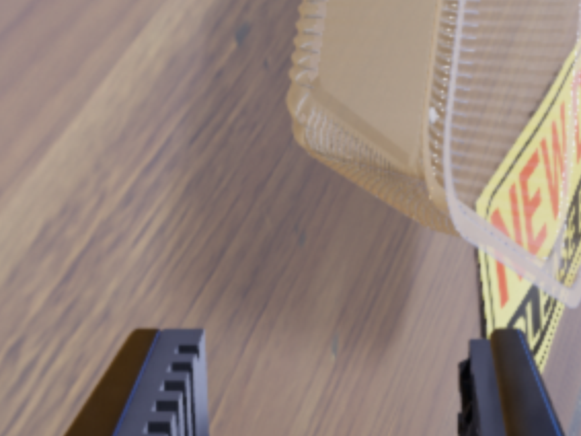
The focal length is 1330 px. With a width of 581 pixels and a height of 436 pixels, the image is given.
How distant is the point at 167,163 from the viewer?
245 mm

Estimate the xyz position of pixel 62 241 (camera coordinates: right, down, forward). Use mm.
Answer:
(-37, 4, 218)

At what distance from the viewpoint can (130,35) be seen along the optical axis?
22.9 cm

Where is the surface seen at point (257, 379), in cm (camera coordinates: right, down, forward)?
(-0.7, 3.5, 28.9)

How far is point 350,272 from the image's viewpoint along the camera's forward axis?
33.0 centimetres

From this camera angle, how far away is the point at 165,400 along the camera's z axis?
11.6 centimetres

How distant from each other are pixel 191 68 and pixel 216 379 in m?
0.065

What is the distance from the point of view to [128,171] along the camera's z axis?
0.765 ft

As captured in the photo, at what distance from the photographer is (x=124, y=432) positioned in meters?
0.110

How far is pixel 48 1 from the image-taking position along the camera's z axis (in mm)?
207

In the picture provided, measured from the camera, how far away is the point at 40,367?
217 mm

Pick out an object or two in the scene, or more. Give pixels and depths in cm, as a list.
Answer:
- clear clamshell container [401,38]: 25.4 cm
